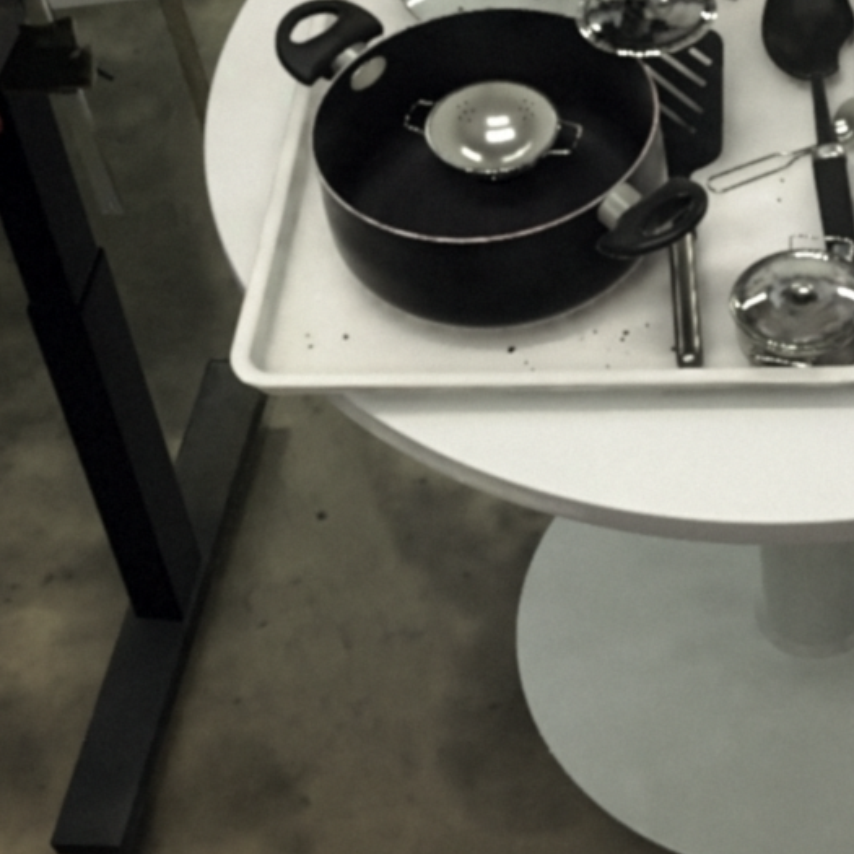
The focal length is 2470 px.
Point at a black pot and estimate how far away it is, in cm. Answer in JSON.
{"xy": [535, 270], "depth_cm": 165.7}
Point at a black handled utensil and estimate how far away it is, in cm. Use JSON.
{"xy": [797, 47], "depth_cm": 191.3}
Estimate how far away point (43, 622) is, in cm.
244.8
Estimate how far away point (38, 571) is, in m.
2.50
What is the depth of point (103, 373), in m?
2.13
